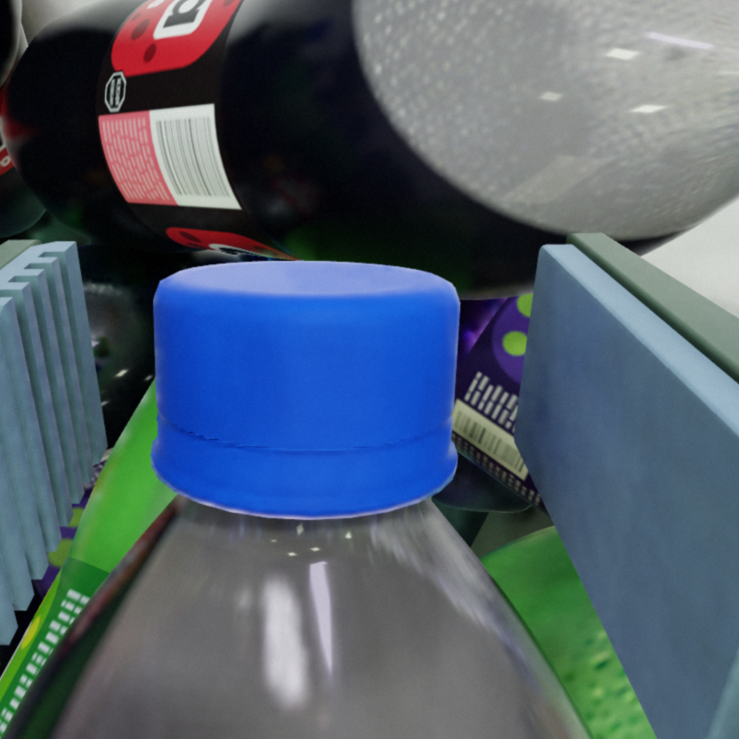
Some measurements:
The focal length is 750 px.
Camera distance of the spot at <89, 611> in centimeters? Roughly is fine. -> approx. 8 cm
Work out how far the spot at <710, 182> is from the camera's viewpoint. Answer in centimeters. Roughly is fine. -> approx. 15 cm
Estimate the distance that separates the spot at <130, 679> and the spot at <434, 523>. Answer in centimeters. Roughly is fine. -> approx. 3 cm
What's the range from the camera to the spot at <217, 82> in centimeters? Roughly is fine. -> approx. 20 cm
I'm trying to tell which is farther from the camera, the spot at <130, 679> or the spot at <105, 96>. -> the spot at <105, 96>
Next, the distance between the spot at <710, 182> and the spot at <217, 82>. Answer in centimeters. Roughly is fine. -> approx. 12 cm
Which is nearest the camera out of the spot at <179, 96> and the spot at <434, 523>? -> the spot at <434, 523>
